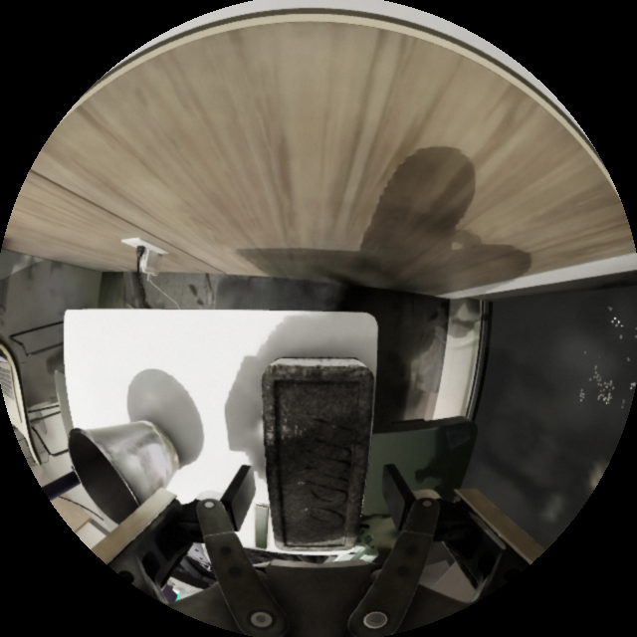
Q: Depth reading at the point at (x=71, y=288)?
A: 669 millimetres.
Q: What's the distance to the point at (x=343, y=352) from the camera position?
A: 123 millimetres.
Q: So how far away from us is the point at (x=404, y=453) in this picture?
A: 168 millimetres.
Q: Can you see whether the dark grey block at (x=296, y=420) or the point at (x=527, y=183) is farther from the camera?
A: The point at (x=527, y=183).
